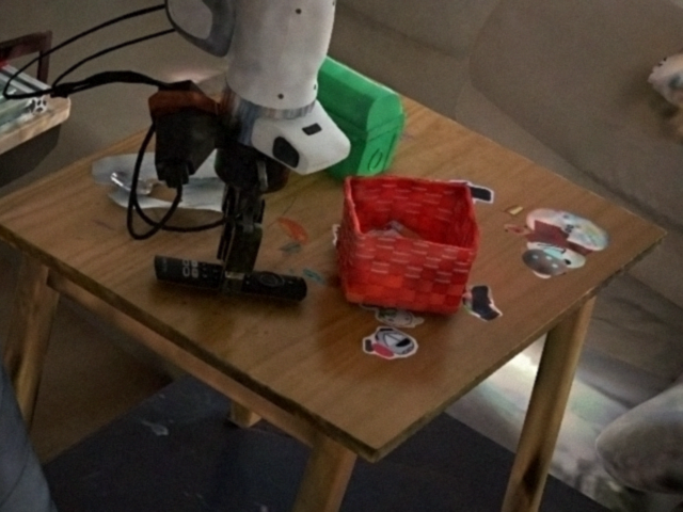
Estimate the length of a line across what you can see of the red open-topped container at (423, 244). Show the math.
Physical span ≈ 15.1 cm
Edges: (337, 236), (478, 250)
Apparent span = √((478 − 337)² + (250 − 236)²) = 142 px
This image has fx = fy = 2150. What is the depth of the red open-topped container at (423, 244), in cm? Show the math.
Depth = focal length × physical span ÷ apparent span = 2150 × 15.1 ÷ 142 = 228.6 cm
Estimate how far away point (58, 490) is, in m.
2.684
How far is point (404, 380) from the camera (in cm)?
209.1
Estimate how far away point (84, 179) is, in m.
2.284
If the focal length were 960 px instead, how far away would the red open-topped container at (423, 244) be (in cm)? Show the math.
Depth = focal length × physical span ÷ apparent span = 960 × 15.1 ÷ 142 = 102.1 cm
